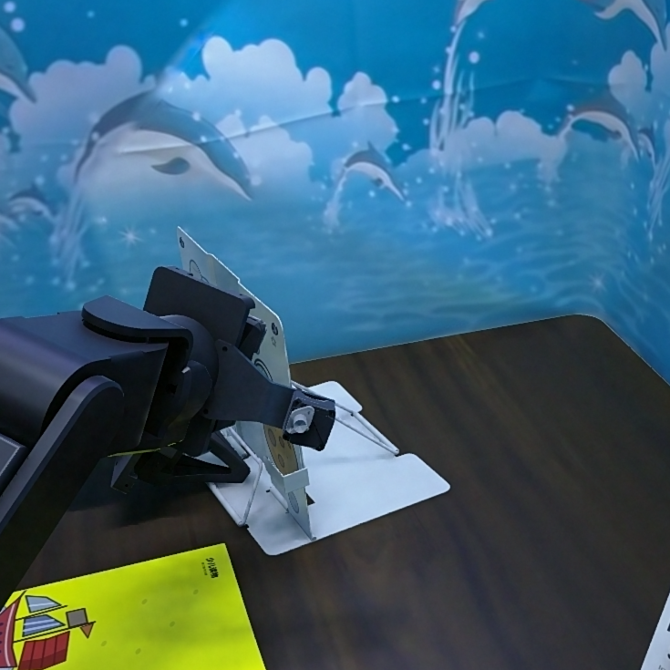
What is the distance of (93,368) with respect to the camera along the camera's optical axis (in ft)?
1.731

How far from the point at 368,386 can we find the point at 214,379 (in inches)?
15.83

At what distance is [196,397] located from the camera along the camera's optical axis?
62.5 cm

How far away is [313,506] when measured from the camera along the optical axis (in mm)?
881

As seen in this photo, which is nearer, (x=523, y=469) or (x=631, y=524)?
(x=631, y=524)

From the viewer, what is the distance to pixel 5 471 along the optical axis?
0.493 meters

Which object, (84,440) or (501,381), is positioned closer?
(84,440)

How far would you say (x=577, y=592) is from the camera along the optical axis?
2.546 feet

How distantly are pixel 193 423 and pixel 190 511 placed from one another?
0.238 meters

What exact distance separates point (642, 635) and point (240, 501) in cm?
32.6

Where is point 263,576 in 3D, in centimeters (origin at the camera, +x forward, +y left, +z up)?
(81.2, 5.2, -17.6)

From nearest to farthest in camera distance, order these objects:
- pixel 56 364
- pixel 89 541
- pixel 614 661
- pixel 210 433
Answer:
pixel 56 364, pixel 210 433, pixel 614 661, pixel 89 541

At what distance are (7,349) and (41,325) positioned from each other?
3.3 centimetres

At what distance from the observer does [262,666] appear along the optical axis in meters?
0.717

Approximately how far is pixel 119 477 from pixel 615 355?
0.493 m

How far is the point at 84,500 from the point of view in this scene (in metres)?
0.909

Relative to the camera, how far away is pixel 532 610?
0.763 metres

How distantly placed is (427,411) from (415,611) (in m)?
0.261

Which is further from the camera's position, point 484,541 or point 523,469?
point 523,469

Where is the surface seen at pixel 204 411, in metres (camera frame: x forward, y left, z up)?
(0.663, 0.078, -0.046)

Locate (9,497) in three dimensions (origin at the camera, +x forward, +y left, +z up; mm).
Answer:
(493, 144, -72)

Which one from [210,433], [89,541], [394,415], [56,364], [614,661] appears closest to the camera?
[56,364]

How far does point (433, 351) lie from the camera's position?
3.600ft
